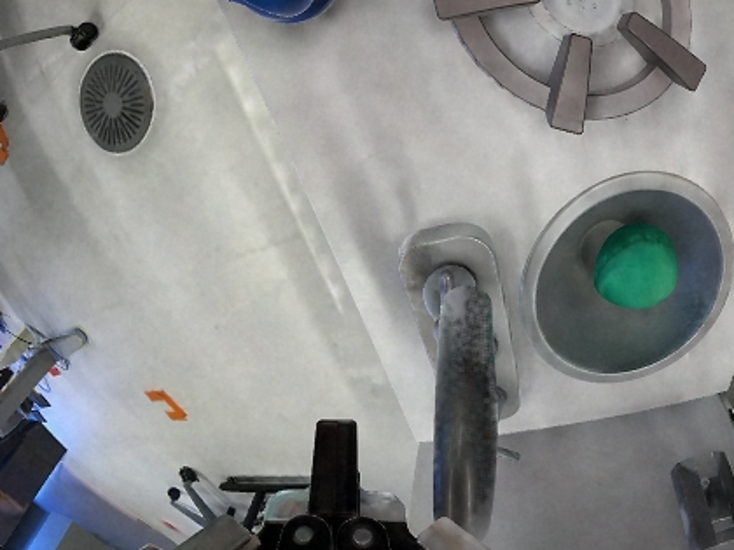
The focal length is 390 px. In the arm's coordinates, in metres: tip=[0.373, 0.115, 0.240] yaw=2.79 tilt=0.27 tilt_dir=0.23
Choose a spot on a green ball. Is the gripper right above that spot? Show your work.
Green ball: pixel (623, 261)
Going straight down, the gripper lands at: (395, 246)
Offset right in the image ≈ 0.152 m
Offset up in the image ≈ 0.009 m, after correcting for the viewing angle (in raw pixels, the point is below the landing spot)
Image right, in the arm's axes = (cos(yaw), sin(yaw)) = (cos(2.79), sin(2.79)) = (-0.939, 0.344)
Image up, in the arm's axes = (-sin(yaw), cos(yaw)) = (-0.344, -0.939)
Move = offset right × image right + offset up × image up = 0.152 × (-0.939, 0.344) + 0.009 × (-0.344, -0.939) = (-0.146, 0.044) m
Target = tip + move = (0.373, 0.115) + (-0.146, 0.044) = (0.227, 0.159) m
Distance to move = √((-0.146)² + 0.044²) = 0.152 m
Lined up (within 0.02 m)? 0.152 ≥ 0.02, so no
